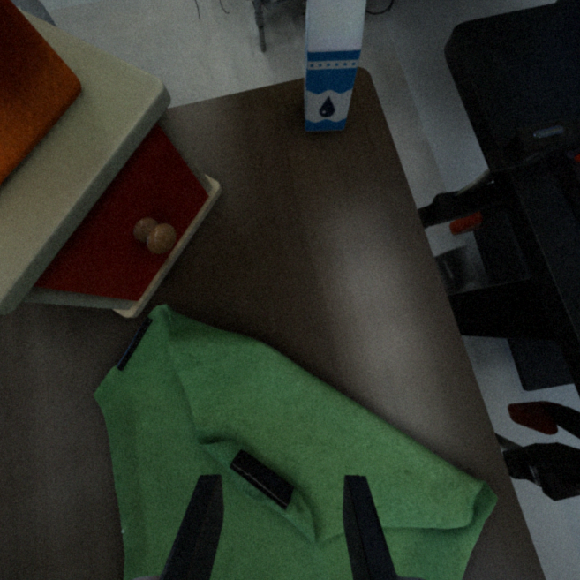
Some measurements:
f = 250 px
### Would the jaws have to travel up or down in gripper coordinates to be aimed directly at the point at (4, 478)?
In gripper coordinates, the vertical direction toward the point at (4, 478) is down.

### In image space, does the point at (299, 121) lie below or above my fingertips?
In the image, the point at (299, 121) is above the fingertips.

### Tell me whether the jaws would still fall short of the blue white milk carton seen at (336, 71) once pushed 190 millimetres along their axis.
No.

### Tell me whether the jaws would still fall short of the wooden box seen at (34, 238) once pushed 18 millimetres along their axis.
Yes.

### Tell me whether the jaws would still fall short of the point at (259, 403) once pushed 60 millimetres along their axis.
Yes.

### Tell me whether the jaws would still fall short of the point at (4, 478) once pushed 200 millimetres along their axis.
No.

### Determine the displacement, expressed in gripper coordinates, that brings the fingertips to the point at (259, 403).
Measured from the fingertips in the gripper frame, the point at (259, 403) lies 22 millimetres left, 36 millimetres down and 101 millimetres forward.

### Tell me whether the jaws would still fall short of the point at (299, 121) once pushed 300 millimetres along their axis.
No.

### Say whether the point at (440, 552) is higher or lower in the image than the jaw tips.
The point at (440, 552) is lower in the image.

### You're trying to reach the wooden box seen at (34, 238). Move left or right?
Going by the photo, left.

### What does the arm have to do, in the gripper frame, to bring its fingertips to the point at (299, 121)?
The hand-frame displacement from the fingertips to the point at (299, 121) is 12 millimetres right, 214 millimetres up and 196 millimetres forward.

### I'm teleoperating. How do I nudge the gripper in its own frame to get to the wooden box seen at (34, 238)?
Move the gripper 122 millimetres left, 96 millimetres up and 41 millimetres forward.

